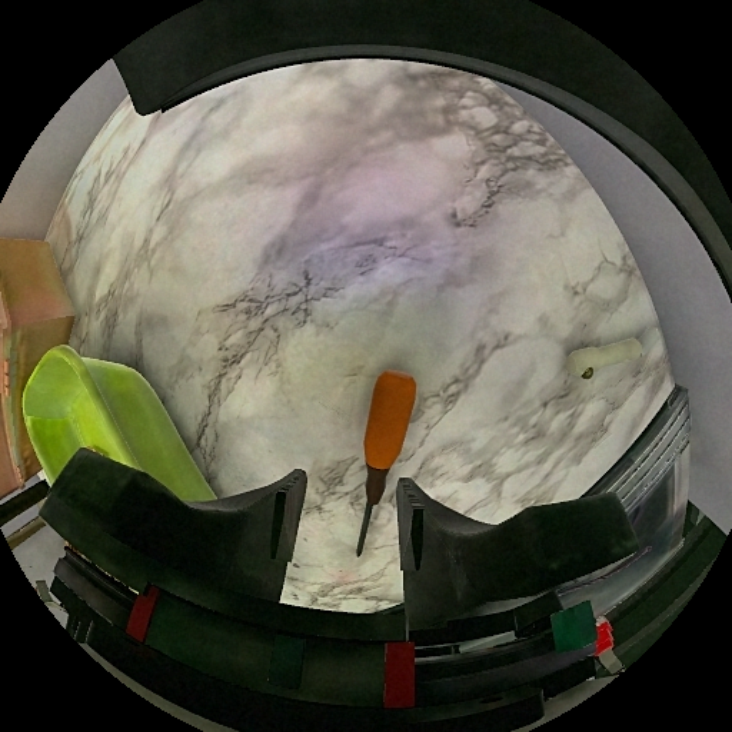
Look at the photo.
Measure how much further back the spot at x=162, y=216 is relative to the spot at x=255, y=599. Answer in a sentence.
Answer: It's 14.7 cm farther away.
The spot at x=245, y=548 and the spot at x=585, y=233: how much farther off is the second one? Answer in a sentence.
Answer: It's 8.8 cm farther away.
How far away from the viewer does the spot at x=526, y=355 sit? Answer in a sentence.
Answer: The depth is 17.7 cm.
